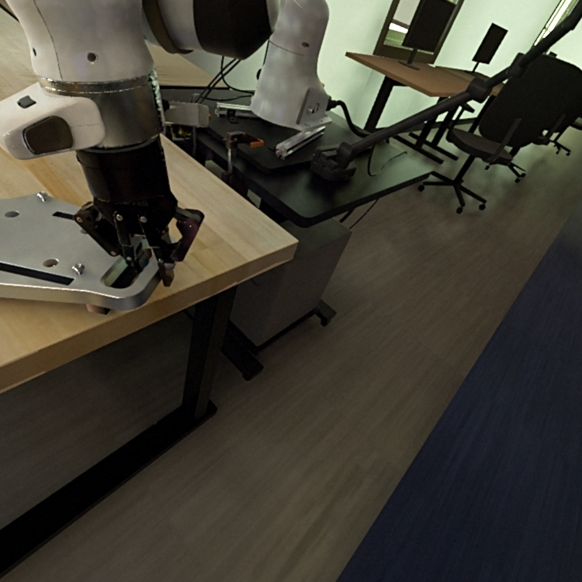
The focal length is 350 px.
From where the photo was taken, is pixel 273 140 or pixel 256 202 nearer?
pixel 273 140

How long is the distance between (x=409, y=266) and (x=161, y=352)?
149.2cm

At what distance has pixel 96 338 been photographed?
412mm

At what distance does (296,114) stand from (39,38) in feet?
2.045

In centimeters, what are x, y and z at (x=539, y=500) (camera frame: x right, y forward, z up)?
(86.8, 122.7, -73.2)

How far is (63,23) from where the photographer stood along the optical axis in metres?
0.226

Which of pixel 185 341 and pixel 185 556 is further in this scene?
pixel 185 341

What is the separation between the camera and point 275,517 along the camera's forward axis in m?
0.966

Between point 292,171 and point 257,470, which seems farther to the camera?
point 257,470

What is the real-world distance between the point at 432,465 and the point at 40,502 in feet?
3.763

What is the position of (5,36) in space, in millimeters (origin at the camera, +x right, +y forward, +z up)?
(-771, 939, 686)

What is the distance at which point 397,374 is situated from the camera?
57.51 inches

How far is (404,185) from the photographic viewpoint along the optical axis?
962mm

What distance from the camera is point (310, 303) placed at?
135.8cm

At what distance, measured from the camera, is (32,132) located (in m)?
0.246

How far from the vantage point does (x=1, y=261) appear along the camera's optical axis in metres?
0.381

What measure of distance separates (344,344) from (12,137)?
1367mm

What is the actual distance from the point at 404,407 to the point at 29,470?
119.3 centimetres

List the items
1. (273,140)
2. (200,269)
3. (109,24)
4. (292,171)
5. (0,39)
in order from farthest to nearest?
(0,39)
(273,140)
(292,171)
(200,269)
(109,24)

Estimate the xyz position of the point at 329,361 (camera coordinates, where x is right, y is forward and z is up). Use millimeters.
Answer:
(156, 1410, -282)

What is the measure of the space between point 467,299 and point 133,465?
184.7cm

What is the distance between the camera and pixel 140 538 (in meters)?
0.855

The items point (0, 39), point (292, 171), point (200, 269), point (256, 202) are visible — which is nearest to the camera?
point (200, 269)
